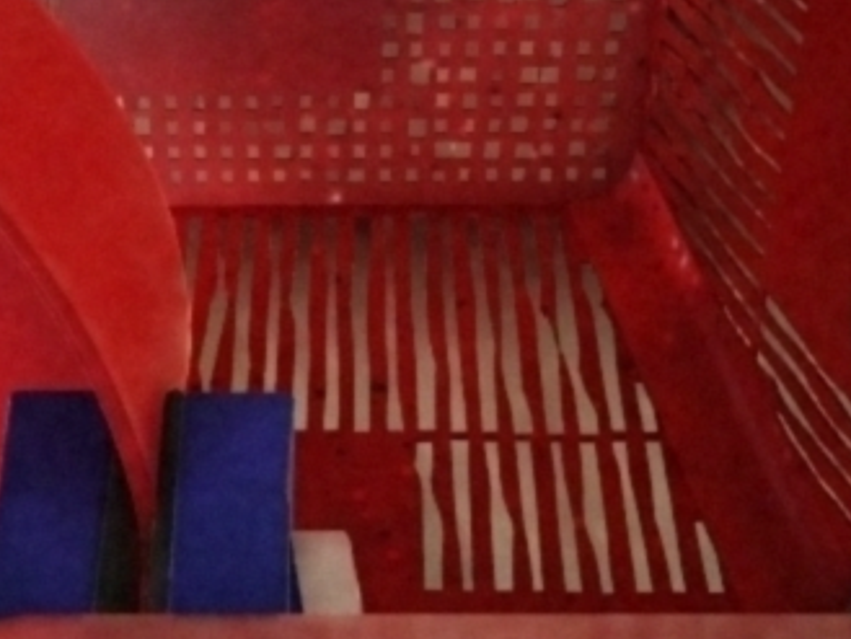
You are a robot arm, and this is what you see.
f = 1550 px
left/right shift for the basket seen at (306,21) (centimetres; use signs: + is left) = -2.2
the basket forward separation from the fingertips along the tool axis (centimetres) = 24.3
